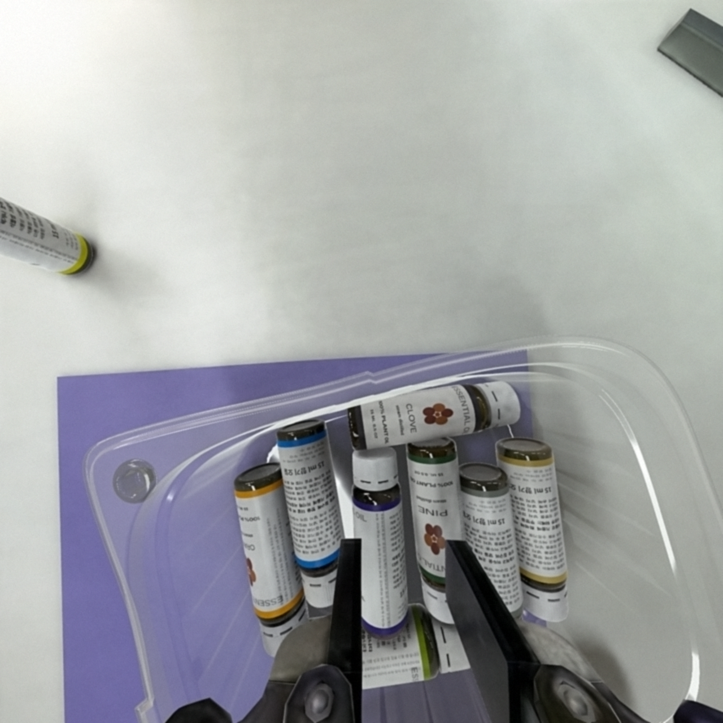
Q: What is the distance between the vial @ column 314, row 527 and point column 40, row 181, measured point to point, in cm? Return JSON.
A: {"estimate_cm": 23.6}
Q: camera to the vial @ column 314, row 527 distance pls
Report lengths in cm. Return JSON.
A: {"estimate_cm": 10.5}
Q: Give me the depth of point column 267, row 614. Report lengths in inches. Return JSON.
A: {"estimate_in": 4.1}
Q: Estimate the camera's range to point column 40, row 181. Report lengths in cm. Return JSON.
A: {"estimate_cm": 13.5}
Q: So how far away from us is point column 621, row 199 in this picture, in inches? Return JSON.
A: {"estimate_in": 5.6}
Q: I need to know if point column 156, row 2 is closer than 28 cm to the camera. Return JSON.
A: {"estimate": true}
